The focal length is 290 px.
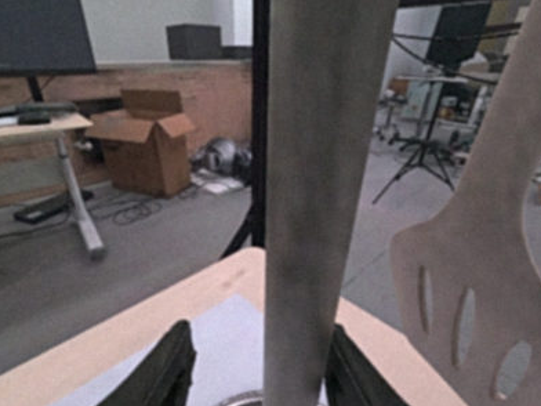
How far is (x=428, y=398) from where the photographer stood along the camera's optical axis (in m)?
0.245

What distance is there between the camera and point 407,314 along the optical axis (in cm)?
15.3

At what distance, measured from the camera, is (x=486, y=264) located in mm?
91

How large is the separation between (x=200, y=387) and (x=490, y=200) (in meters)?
0.236

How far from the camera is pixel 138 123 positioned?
5.755 ft

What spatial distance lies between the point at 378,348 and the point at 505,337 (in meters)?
0.218

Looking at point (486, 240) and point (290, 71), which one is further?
point (486, 240)

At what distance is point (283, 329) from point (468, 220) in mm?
63

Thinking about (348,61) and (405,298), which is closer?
(348,61)

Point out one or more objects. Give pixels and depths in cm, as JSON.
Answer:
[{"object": "slotted spatula", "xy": [512, 287], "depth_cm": 8.6}]

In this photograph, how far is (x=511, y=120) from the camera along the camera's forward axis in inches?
2.80

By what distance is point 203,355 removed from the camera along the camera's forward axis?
24.6 cm

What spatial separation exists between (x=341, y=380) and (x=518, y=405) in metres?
0.079

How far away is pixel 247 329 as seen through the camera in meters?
0.276

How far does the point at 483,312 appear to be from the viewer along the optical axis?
0.333 feet

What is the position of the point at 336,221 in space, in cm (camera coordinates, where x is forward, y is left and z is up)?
(5.5, -1.2, -0.4)

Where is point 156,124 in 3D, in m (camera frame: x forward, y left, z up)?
(1.757, 0.714, 0.464)
